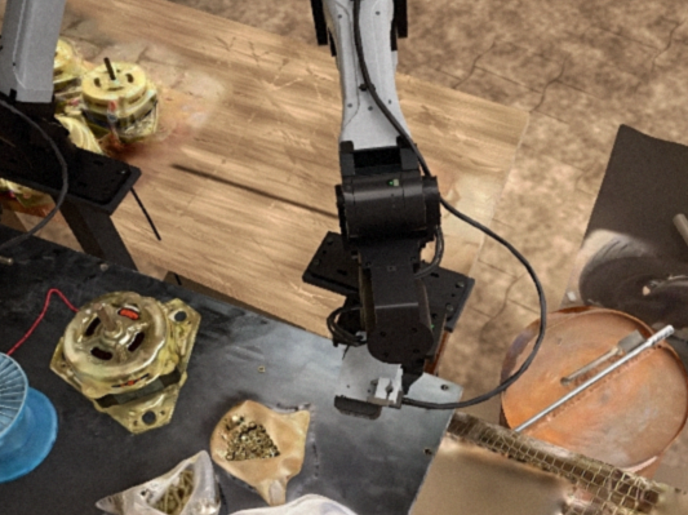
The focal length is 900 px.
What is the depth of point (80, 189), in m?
1.220
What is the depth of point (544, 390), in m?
1.470
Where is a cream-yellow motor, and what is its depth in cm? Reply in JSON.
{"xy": [137, 110], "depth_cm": 154.1}
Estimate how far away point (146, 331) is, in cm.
102.6
